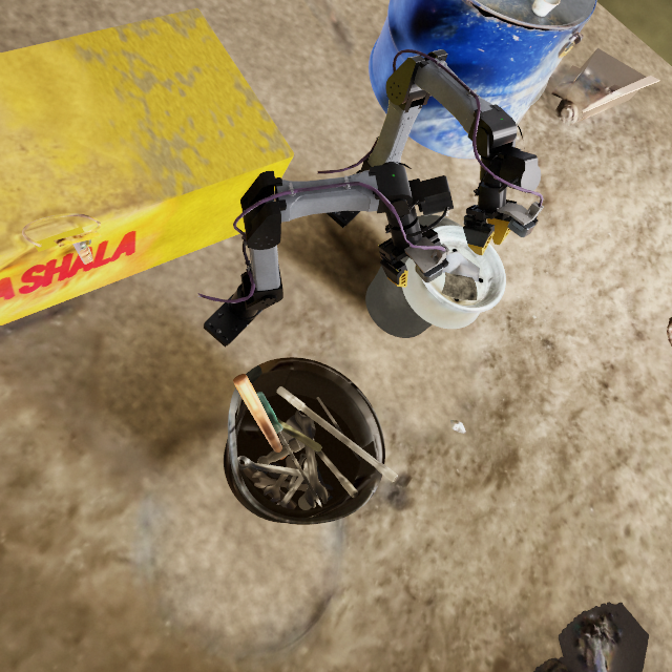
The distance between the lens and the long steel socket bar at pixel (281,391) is 6.4 feet.
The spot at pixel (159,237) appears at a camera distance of 6.5 feet.
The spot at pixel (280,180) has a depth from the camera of 5.6 feet.
